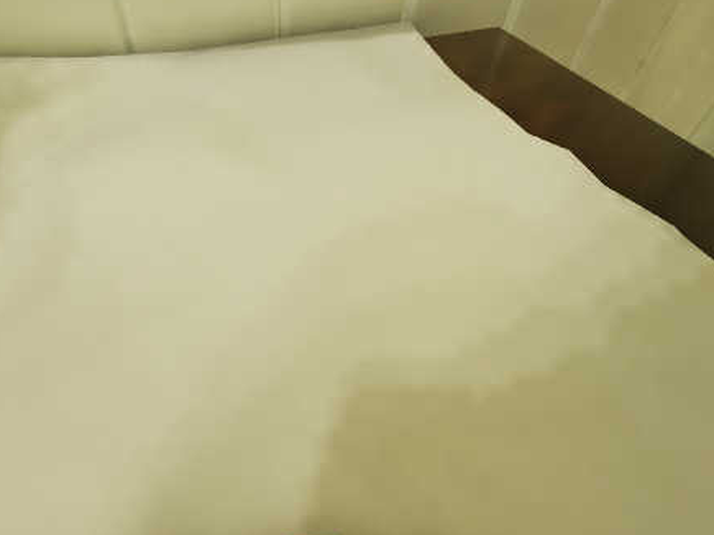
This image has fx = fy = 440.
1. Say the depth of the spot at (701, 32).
17.2 inches, roughly.
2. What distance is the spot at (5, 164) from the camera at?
The camera is 6.1 inches from the spot at (5, 164).
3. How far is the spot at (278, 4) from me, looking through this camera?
Depth: 9.6 inches.
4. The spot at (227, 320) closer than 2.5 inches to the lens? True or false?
false
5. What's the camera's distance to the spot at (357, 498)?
Maybe 3.9 inches.
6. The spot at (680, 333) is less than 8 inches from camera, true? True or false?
true
